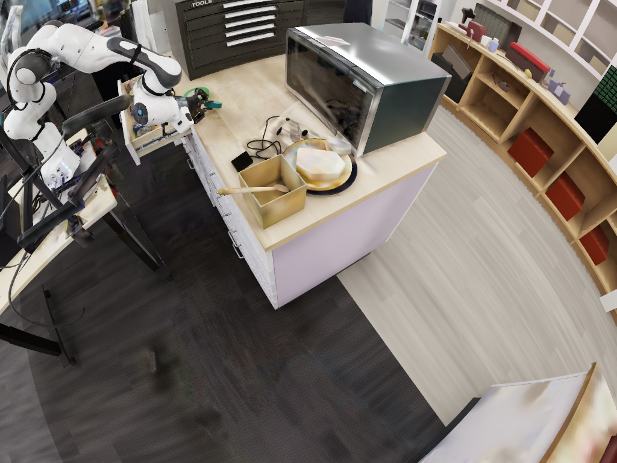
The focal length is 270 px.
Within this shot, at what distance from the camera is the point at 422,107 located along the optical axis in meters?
0.826

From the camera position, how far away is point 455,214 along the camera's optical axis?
1931mm

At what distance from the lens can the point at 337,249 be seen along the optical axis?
44.94 inches

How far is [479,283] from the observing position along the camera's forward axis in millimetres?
1661

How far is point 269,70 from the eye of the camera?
46.10 inches

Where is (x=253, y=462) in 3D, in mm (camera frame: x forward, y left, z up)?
(1059, 292, -1219)

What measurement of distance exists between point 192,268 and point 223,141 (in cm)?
96.0

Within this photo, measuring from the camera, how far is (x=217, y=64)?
1113 mm

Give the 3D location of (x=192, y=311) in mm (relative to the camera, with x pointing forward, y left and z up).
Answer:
(1444, 675, -465)

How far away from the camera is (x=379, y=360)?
1.391m

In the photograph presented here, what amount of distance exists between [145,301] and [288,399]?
102.5cm

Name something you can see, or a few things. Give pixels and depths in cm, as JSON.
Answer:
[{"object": "drawer", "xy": [268, 274], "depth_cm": 91.9}, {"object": "plate", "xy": [346, 173], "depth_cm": 82.3}, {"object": "microwave", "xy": [338, 86], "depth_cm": 76.4}]

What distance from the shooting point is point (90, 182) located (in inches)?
17.63

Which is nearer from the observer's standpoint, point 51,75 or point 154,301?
point 51,75

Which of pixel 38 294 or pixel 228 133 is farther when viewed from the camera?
pixel 38 294

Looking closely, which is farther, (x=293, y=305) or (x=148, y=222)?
(x=148, y=222)

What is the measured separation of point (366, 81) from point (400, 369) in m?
1.444

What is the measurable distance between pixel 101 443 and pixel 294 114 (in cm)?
211.3
